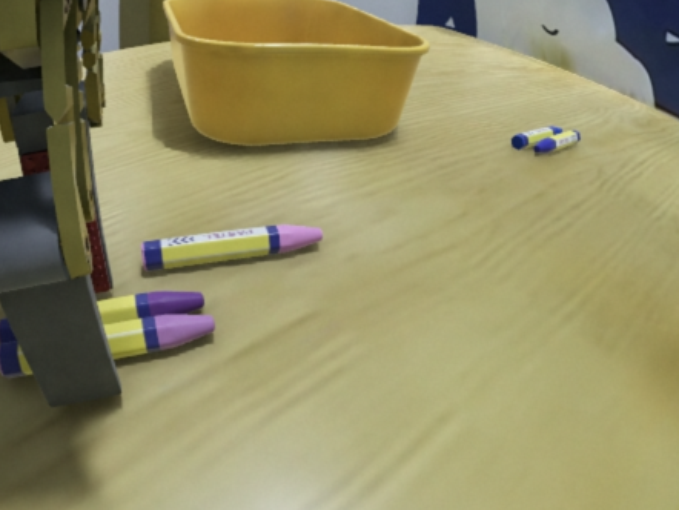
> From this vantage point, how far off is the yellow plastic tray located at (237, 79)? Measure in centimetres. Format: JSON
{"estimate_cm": 26.1}
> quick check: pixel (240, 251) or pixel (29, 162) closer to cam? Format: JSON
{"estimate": "pixel (29, 162)"}
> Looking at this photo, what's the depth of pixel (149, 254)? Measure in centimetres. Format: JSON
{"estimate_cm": 18.7}
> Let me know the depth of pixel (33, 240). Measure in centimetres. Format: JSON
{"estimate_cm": 7.8}
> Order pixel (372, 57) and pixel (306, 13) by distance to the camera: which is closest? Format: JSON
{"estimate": "pixel (372, 57)"}
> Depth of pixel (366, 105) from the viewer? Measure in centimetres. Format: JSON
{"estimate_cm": 29.7}
